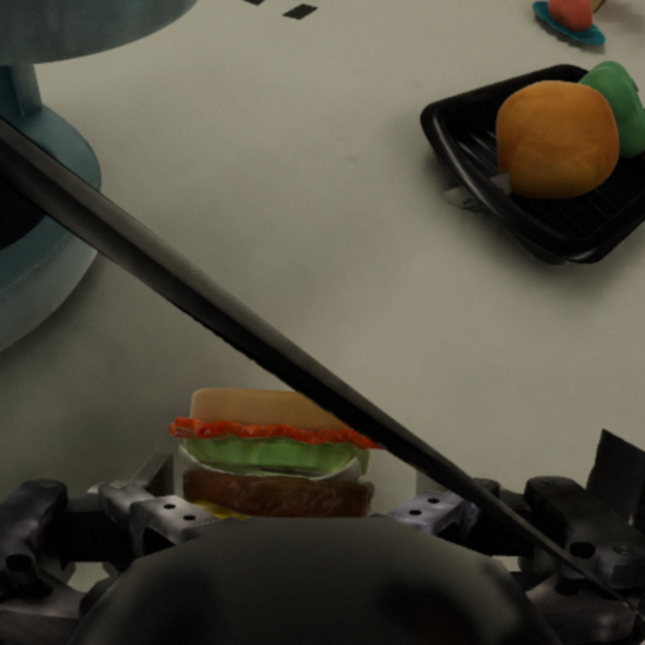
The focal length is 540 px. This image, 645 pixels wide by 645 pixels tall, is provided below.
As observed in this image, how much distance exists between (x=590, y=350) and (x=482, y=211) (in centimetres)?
11.0

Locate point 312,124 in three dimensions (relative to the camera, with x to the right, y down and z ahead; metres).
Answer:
(-0.006, -0.135, 0.348)

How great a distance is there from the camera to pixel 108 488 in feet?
0.44

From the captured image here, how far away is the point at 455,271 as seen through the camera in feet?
0.98

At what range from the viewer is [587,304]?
0.30m

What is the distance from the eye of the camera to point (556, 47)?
1.622ft

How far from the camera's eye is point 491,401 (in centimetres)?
26.0

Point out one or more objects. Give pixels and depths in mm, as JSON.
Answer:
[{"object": "red toy fruit", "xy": [573, 6], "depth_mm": 490}, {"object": "orange round toy", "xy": [562, 143], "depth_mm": 276}]

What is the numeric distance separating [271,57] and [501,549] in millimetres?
381

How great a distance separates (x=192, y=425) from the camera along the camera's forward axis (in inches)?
6.44

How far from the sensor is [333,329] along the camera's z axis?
0.27m

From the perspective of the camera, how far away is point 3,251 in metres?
0.21

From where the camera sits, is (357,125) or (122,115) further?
(357,125)

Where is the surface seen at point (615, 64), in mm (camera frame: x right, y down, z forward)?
(248, -203, 362)

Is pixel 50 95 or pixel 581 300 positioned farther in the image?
pixel 50 95

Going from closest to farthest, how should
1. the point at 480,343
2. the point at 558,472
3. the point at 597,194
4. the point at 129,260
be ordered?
1. the point at 129,260
2. the point at 558,472
3. the point at 480,343
4. the point at 597,194

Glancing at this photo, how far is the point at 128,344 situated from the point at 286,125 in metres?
0.19

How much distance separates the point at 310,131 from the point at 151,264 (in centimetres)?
33.9
